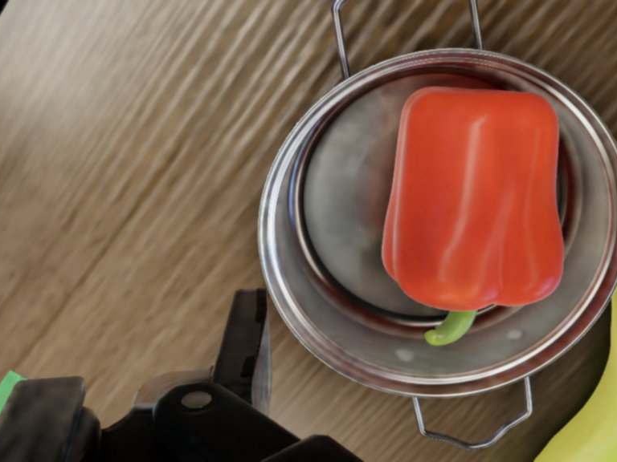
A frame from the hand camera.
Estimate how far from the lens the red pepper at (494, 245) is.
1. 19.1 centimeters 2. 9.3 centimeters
1

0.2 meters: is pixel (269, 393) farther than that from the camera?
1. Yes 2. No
2

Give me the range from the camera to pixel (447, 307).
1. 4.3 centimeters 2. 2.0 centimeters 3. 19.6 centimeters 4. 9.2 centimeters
3

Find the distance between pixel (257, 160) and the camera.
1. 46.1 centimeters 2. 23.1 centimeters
2

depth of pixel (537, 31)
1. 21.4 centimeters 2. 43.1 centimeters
1

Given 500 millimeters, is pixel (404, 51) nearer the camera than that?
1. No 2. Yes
2

